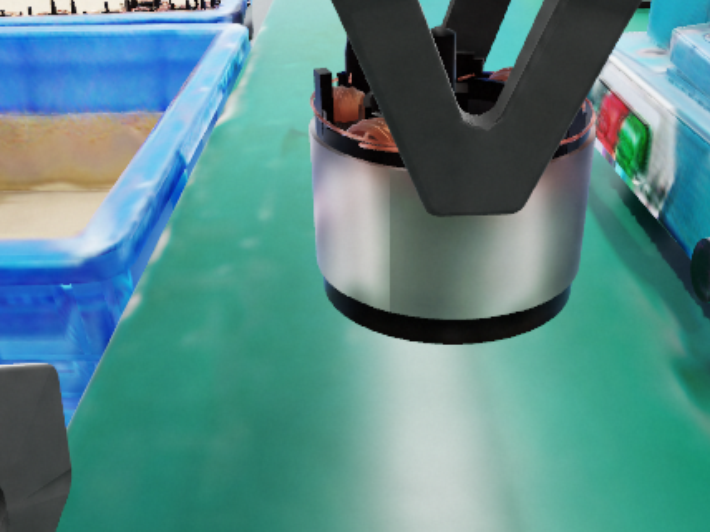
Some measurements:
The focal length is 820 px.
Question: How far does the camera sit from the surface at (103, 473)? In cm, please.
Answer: 20.6 centimetres

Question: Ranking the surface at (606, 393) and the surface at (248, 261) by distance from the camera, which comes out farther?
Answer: the surface at (248, 261)

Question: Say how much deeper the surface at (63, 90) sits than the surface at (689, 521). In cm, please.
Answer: 44.2 centimetres

